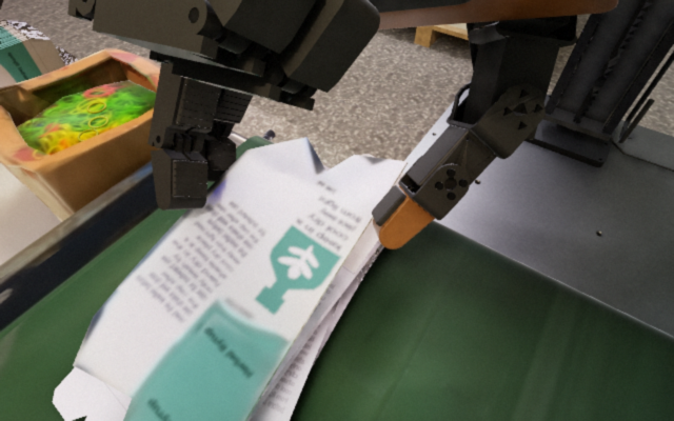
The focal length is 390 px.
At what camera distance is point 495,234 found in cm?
70.5

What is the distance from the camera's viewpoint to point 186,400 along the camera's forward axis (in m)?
0.18

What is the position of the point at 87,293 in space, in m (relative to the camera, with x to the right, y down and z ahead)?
(-0.179, 0.059, 0.280)

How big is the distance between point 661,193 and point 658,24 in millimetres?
315

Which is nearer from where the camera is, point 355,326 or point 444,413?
point 444,413

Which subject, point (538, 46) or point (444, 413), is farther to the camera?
point (444, 413)

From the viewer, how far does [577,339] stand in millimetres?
259

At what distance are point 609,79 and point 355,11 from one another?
862mm

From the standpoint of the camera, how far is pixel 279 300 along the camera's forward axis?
0.678ft

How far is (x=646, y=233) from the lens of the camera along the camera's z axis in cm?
70.8

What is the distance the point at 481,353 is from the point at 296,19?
23.0 cm

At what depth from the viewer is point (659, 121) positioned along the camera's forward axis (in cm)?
155.3

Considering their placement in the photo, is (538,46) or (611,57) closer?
(538,46)

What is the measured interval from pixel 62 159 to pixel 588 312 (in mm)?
433

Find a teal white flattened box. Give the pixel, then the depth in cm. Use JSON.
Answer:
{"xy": [196, 361], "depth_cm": 18.9}

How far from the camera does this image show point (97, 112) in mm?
396

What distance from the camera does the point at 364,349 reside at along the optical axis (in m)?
0.25

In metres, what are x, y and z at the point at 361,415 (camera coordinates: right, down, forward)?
(0.015, 0.121, 0.230)
